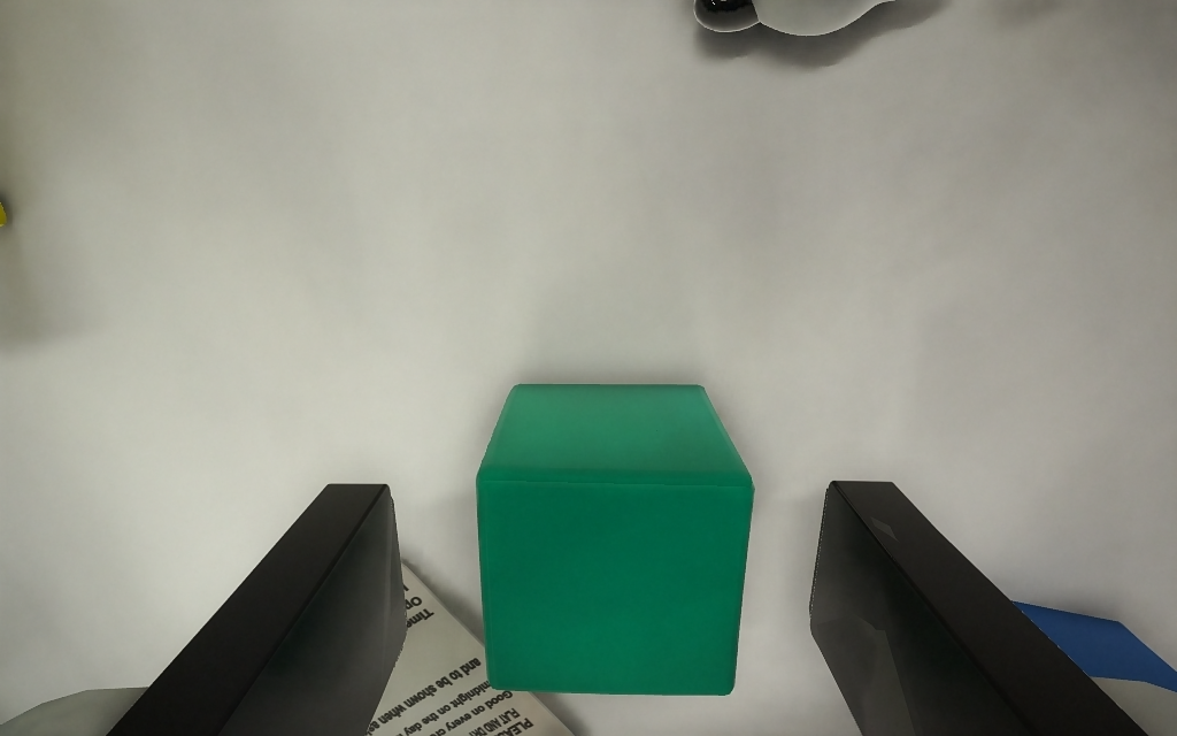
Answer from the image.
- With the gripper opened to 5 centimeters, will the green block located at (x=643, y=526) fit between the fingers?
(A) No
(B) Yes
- (B) Yes
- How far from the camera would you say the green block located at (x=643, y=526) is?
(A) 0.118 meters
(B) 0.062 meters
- (B) 0.062 meters
